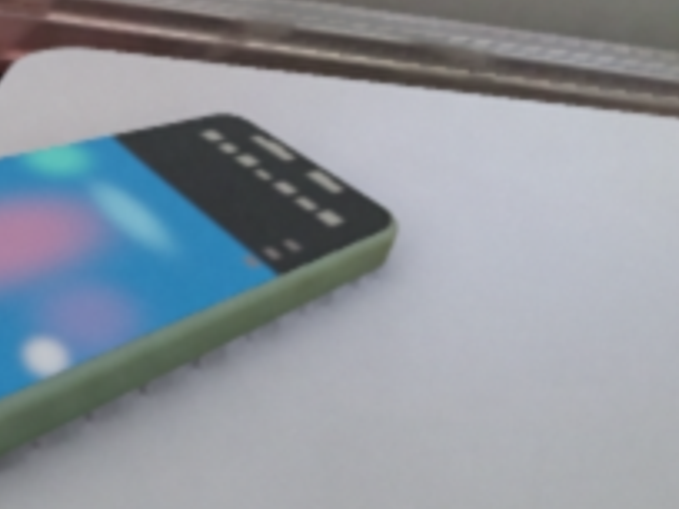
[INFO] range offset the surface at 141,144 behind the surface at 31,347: 3 in
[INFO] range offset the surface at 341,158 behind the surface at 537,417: 3 in
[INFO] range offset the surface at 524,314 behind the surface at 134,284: 2 in
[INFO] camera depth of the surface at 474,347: 7 in
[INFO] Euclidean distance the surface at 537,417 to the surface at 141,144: 5 in
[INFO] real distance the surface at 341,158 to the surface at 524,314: 3 in
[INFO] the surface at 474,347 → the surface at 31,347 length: 4 in
